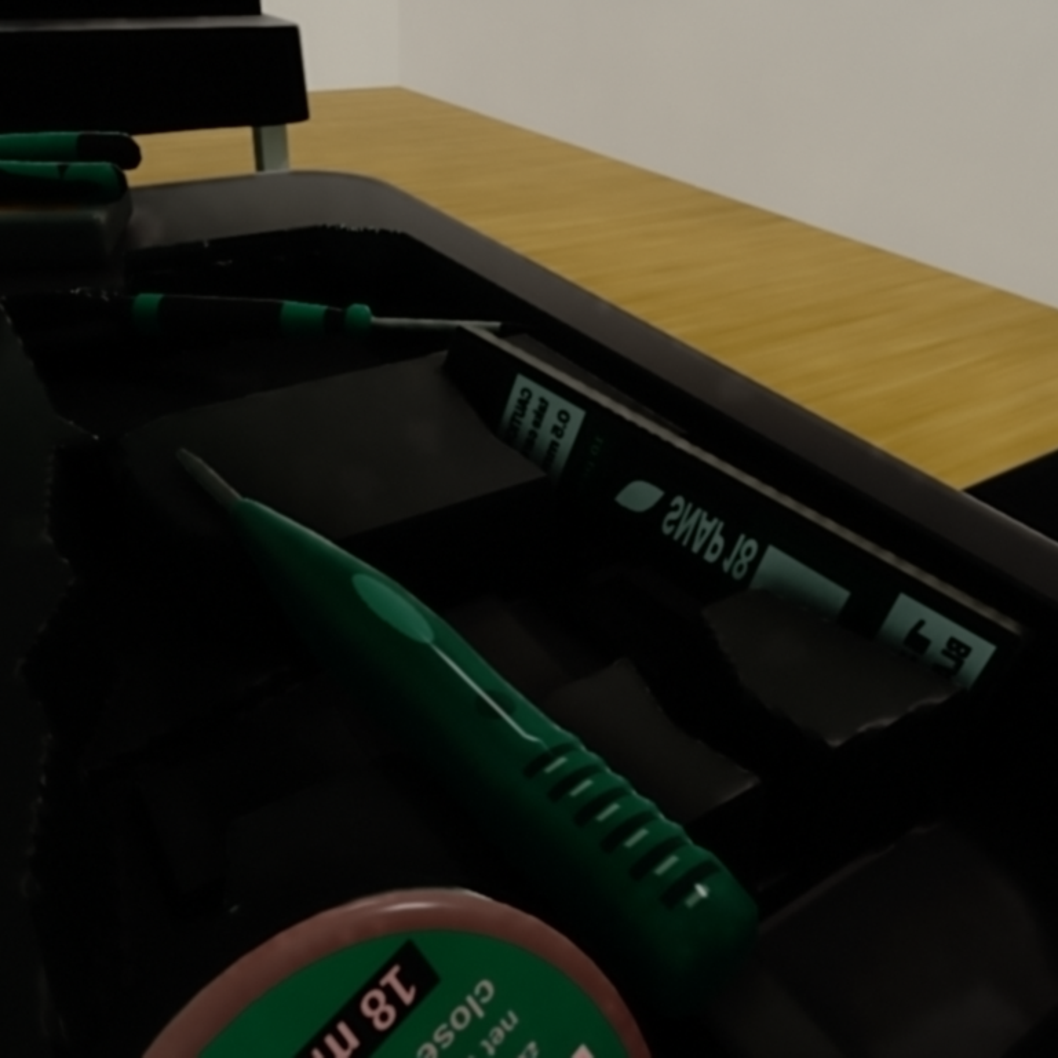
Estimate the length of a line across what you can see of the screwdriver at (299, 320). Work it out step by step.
Actual size ≈ 12.0 cm
Edges: (107, 312), (539, 330)
Size in pixels = √((539 − 107)² + (330 − 312)²) = 432 px
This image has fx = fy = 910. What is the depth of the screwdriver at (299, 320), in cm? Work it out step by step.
Depth = focal length × actual size ÷ size in pixels = 910 × 12.0 ÷ 432 = 25.3 cm
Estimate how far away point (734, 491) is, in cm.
15.7
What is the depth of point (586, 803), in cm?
9.5
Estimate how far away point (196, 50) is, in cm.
107.0
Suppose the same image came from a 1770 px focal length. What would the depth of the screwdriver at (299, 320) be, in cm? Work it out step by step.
Depth = focal length × actual size ÷ size in pixels = 1770 × 12.0 ÷ 432 = 49.2 cm
